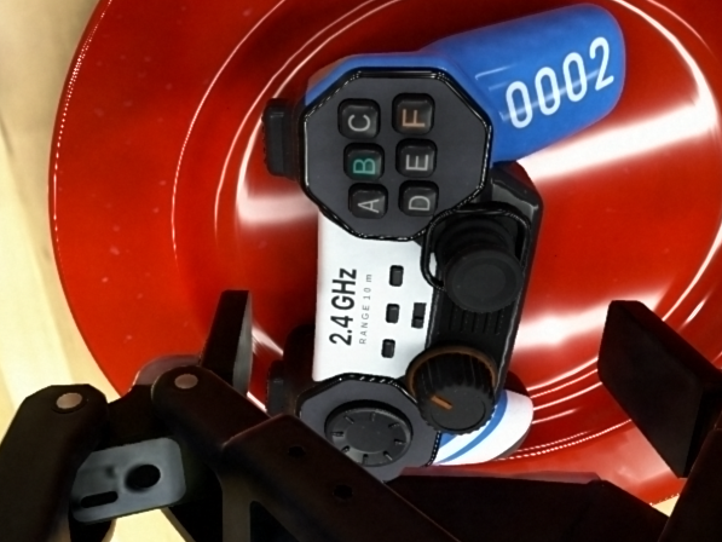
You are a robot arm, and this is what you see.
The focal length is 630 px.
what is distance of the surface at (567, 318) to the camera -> 23.3 cm
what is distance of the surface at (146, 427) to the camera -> 10.5 cm
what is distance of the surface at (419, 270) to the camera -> 17.0 cm
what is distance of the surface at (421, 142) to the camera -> 14.7 cm
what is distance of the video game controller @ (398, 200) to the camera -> 15.7 cm
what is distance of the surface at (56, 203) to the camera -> 16.9 cm
